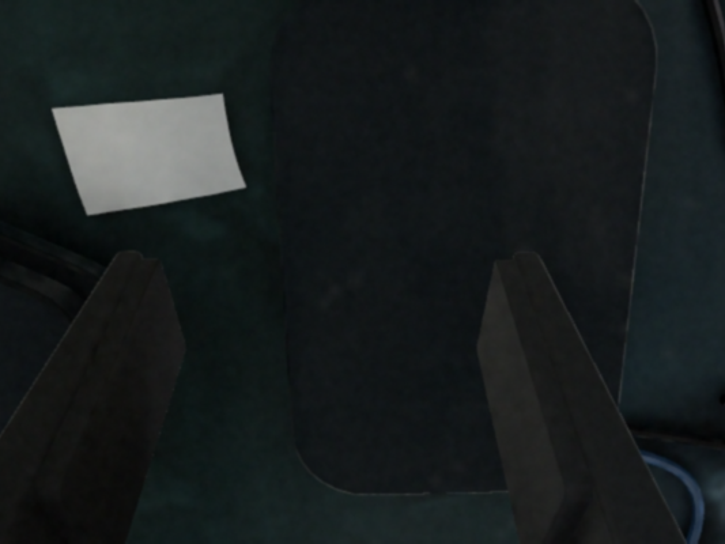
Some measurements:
Range to the small paper slip at (131, 142)?
Options: 21 centimeters | 85 centimeters | 43 centimeters
21 centimeters
Length of the straight line joining the point at (543, 517) and the point at (203, 33)?
Options: 20 centimeters | 31 centimeters | 48 centimeters
20 centimeters
Using depth, how far is the small paper slip at (131, 142) from the black cable at (714, 15)?
Options: 22 centimeters | 13 centimeters
22 centimeters
What's the camera's distance to the point at (543, 517)?
Options: 14 centimeters | 7 centimeters
7 centimeters
I'd like the distance from the camera to the point at (203, 33).
Options: 40 centimeters | 11 centimeters | 21 centimeters
21 centimeters
Given the point at (286, 502) and the black cable at (714, 15), return the one farther from the camera.
Options: the point at (286, 502) | the black cable at (714, 15)
the point at (286, 502)
